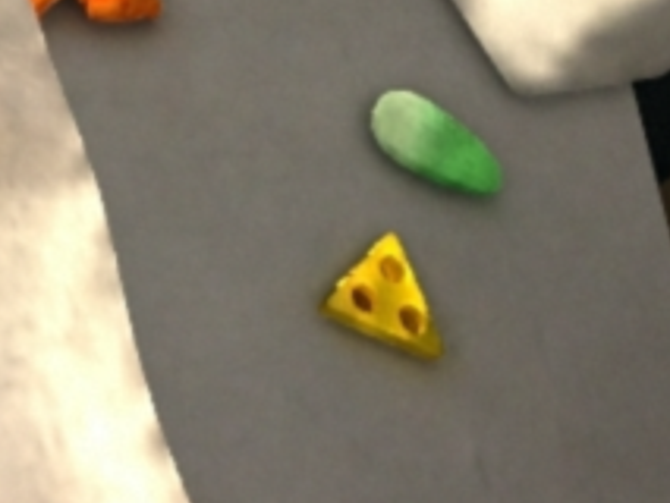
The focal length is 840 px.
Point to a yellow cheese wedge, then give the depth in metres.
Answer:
(404, 322), 0.353 metres

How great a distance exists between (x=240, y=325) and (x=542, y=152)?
222mm

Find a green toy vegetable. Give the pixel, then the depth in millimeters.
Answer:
(457,149), 410 millimeters

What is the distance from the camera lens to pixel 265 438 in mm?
298

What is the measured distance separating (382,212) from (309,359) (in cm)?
8.6

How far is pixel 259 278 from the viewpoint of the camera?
32.7 cm

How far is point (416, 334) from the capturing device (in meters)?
0.347

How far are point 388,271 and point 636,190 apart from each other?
0.196 meters

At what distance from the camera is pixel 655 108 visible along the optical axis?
0.743 m

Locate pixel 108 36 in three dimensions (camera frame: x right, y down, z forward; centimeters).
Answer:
(-9.6, -9.1, 34.1)

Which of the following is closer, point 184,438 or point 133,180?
point 184,438

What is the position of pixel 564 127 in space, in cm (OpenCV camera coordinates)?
(12.2, -6.9, 48.7)

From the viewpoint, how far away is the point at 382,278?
13.81 inches

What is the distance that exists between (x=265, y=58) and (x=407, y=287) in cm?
12.3

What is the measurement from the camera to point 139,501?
0.587 ft

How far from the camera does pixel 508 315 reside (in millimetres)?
392

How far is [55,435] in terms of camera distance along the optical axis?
171mm
